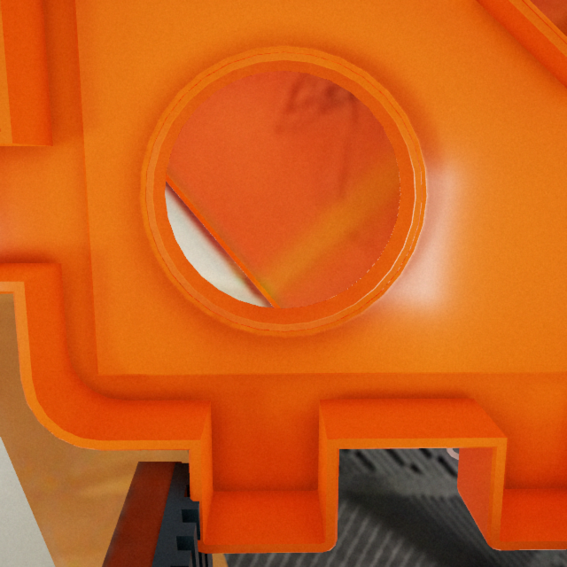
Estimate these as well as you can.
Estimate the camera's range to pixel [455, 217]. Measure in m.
0.08m
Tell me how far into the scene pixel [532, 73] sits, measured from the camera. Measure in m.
0.08m
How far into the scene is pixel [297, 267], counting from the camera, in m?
0.16m
